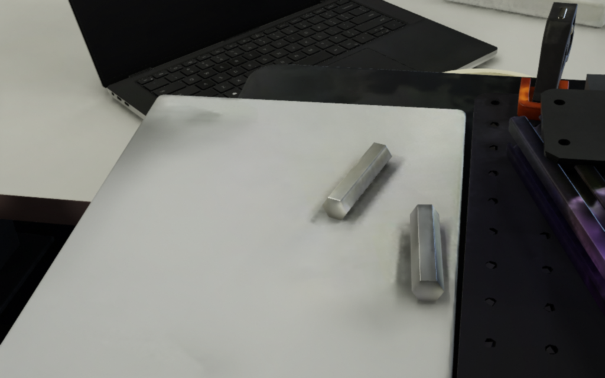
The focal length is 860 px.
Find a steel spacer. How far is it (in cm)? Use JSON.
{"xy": [427, 271], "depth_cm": 39.0}
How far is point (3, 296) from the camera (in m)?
1.754
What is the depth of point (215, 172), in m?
0.485
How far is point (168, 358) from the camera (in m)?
0.373
